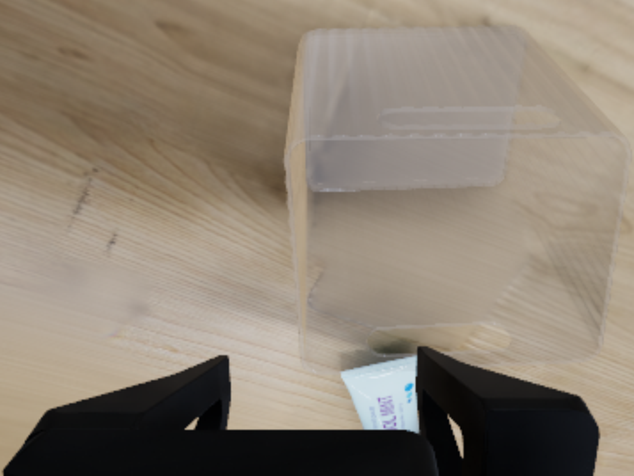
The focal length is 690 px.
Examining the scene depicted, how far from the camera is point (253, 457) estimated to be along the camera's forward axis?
114 mm

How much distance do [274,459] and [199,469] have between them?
0.01m

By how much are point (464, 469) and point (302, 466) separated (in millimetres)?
40

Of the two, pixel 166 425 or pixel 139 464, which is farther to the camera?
pixel 166 425

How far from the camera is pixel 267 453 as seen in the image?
0.11 metres

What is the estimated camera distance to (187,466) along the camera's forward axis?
0.369 feet

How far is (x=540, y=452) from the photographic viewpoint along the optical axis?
0.12 m

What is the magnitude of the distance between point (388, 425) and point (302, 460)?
11.93 inches

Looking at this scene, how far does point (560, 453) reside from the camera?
0.12m

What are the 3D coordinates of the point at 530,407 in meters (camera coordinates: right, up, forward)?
(0.037, -0.030, 0.117)

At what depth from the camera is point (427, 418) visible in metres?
0.18

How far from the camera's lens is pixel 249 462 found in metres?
0.11

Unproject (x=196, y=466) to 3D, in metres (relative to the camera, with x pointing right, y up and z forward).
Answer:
(-0.020, -0.038, 0.113)

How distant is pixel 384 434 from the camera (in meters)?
0.12

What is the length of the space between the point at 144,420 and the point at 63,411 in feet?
0.05
